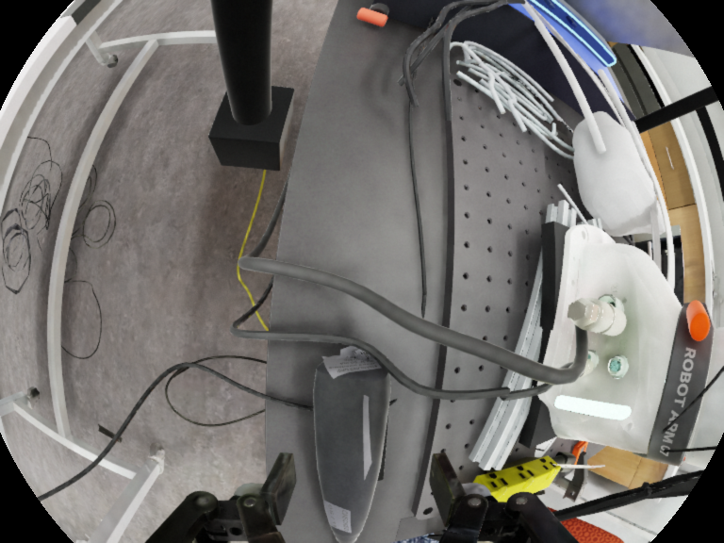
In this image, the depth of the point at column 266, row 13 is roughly 89 millimeters.
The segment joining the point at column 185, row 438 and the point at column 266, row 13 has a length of 1187 millimeters.
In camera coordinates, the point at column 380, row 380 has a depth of 143 millimeters.
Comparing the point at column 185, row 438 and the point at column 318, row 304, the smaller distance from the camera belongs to the point at column 318, row 304.
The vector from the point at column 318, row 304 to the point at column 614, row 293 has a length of 235 millimeters.
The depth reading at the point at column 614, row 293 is 152 millimeters.
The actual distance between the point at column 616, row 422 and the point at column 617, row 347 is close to 58 millimeters.
